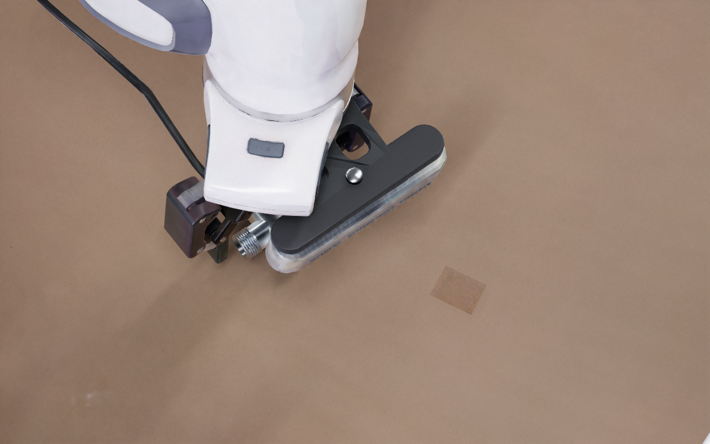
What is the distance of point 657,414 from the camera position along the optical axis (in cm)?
179.9

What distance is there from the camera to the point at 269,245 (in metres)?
1.63

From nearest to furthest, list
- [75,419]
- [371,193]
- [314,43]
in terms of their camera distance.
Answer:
[314,43], [371,193], [75,419]

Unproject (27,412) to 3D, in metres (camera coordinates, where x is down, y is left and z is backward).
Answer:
(0.120, 0.206, -1.774)

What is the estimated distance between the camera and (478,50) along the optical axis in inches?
75.02

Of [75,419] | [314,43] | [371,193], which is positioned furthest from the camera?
[75,419]

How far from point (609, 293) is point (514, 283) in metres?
0.06

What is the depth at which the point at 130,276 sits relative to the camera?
181.9cm

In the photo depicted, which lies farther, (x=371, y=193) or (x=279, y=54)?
(x=371, y=193)

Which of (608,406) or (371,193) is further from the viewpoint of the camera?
(608,406)

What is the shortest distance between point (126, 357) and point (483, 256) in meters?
0.24

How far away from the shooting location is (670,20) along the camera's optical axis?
1.93m

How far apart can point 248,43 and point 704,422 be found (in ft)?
1.47

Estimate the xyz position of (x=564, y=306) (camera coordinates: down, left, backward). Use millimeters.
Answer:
(55, -136, -1828)

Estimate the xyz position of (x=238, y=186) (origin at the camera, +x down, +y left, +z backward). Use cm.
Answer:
(-2.0, 6.6, -159.6)

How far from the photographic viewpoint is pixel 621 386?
180.6cm

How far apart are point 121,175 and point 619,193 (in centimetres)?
32.9

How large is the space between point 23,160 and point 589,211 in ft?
1.23

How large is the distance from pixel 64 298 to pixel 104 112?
0.449 ft

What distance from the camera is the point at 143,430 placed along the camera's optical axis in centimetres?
177.4

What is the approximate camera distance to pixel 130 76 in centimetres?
174.1

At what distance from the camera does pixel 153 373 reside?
1.79 metres

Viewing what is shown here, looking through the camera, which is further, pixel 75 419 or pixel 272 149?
pixel 75 419
